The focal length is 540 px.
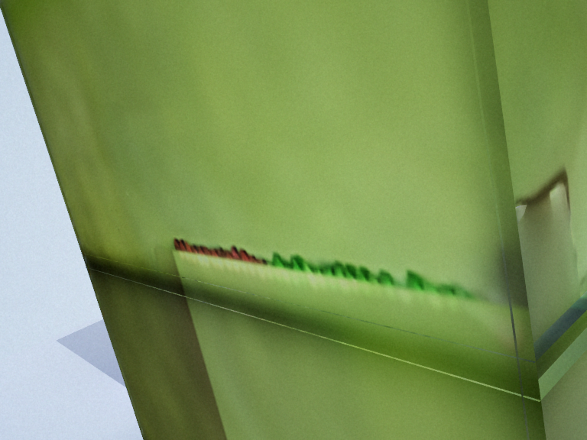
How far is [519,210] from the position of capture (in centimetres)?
38.0
